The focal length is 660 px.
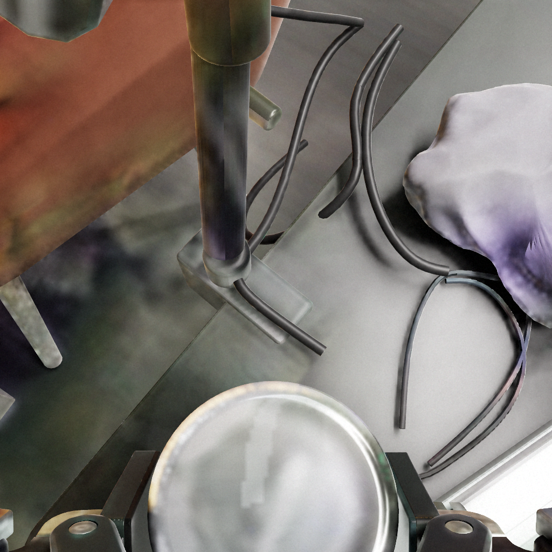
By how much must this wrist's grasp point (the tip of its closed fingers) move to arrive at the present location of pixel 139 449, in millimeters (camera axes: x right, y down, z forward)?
(-54, 16, 95)

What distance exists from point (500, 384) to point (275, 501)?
0.174 meters

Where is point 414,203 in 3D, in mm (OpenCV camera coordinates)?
(61, -32, 290)

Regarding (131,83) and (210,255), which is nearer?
(210,255)

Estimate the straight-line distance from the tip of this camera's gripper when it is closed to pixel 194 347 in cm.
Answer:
11.6

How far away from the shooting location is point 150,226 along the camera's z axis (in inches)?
43.75

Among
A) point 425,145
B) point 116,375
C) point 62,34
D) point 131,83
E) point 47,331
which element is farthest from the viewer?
point 116,375

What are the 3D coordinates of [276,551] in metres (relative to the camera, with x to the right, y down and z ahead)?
(0.000, 0.054, 0.131)

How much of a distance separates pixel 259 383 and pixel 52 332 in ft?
3.211

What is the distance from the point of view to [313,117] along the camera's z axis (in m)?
1.177

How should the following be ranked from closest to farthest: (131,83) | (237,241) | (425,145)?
(237,241) → (425,145) → (131,83)

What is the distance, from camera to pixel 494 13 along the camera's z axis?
341 millimetres

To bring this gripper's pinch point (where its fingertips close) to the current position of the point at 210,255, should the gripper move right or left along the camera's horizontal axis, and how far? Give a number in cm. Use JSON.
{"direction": "left", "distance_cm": 2.5}

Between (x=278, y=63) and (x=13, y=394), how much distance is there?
72.9 cm

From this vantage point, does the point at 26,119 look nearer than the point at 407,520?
No

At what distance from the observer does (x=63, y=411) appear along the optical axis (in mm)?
1018

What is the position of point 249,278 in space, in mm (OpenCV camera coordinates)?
(-11, 1, 287)

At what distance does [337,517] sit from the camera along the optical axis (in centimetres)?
13.3

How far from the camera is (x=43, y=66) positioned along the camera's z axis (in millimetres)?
413

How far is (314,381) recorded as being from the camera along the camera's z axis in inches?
10.94

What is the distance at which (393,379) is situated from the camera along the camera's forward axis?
27.9cm

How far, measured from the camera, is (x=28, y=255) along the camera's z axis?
670 mm

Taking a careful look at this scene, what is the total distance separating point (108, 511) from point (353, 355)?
163 mm

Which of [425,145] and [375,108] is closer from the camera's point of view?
[425,145]

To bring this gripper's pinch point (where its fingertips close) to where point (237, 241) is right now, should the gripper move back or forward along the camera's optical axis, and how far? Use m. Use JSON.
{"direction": "forward", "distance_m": 0.083}

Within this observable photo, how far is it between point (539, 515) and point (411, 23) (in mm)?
1250

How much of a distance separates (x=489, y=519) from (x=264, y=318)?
0.514ft
